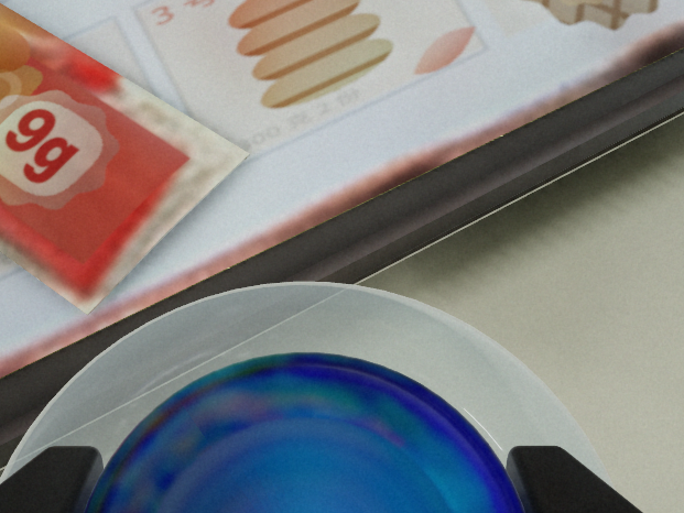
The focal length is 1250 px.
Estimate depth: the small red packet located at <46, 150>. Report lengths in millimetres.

311 mm

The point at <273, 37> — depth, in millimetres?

332 mm

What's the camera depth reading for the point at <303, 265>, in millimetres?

316 mm

